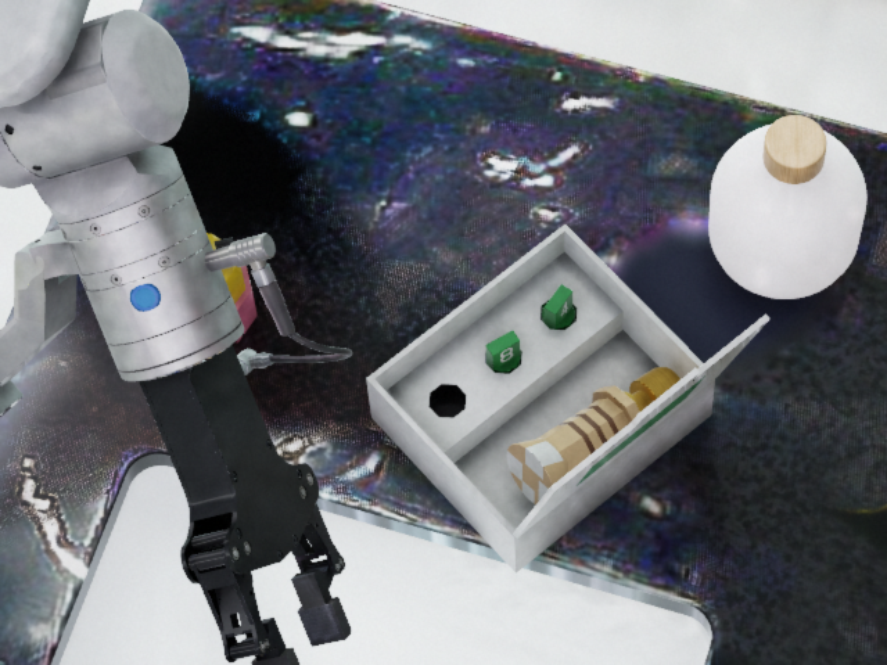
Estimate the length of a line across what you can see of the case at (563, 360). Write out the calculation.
Real span ≈ 11.8 cm
Edge pixels: (496, 277), (649, 465)
Span in the image = √((649 − 496)² + (465 − 277)²) = 242 px
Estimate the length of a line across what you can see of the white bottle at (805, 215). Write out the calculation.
Real span ≈ 7.5 cm
Edge pixels: (709, 205), (863, 221)
Span in the image = √((863 − 709)² + (221 − 205)²) = 155 px
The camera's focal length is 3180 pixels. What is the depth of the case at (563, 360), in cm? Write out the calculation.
Distance = focal length × real span / span in the image = 3180 × 11.8 / 242 = 155.1 cm
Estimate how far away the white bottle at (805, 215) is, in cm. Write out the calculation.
Distance = focal length × real span / span in the image = 3180 × 7.5 / 155 = 153.9 cm
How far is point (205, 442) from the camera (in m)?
1.355
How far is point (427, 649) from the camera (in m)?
1.620
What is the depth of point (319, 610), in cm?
141.7
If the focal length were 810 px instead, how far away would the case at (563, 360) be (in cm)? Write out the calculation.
Distance = focal length × real span / span in the image = 810 × 11.8 / 242 = 39.5 cm
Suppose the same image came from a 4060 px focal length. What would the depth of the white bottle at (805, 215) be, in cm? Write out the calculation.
Distance = focal length × real span / span in the image = 4060 × 7.5 / 155 = 196.5 cm
